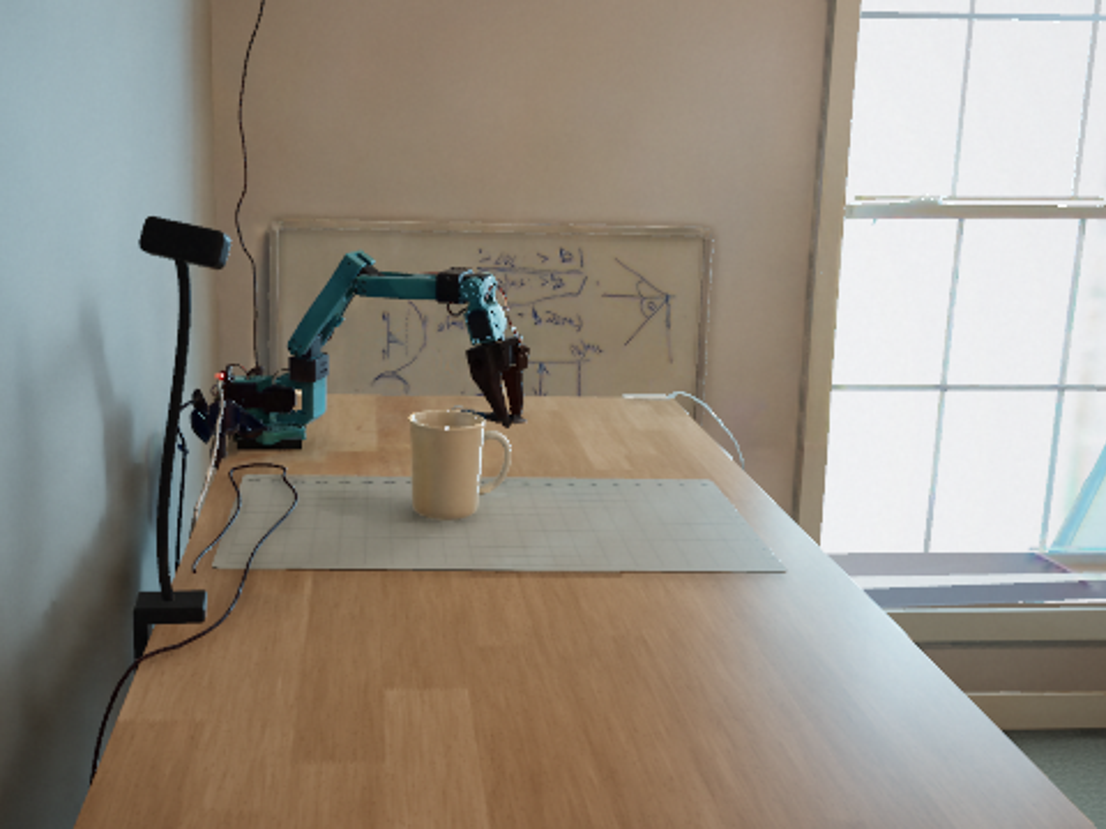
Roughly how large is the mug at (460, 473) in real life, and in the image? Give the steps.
Real span ~ 11.8 cm
Opposite edges: (458, 410), (463, 517)
Span in pixels = sqrt((463 - 458)**2 + (517 - 410)**2) = 107 px
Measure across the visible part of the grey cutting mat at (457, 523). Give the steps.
Real span ~ 52.6 cm
Opposite edges: (235, 522), (750, 525)
Span in pixels = sqrt((750 - 235)**2 + (525 - 522)**2) = 515 px
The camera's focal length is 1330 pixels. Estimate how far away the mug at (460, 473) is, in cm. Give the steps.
Depth = focal length * real span / span in pixels = 1330 * 11.8 / 107 = 146.7 cm
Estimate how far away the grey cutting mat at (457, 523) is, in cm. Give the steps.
Depth = focal length * real span / span in pixels = 1330 * 52.6 / 515 = 135.8 cm
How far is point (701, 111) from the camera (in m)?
2.554
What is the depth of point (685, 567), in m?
1.240
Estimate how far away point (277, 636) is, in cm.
107.0
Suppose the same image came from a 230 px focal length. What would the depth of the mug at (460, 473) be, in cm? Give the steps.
Depth = focal length * real span / span in pixels = 230 * 11.8 / 107 = 25.4 cm
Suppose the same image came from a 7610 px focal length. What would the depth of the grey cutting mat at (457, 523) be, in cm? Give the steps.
Depth = focal length * real span / span in pixels = 7610 * 52.6 / 515 = 777.3 cm
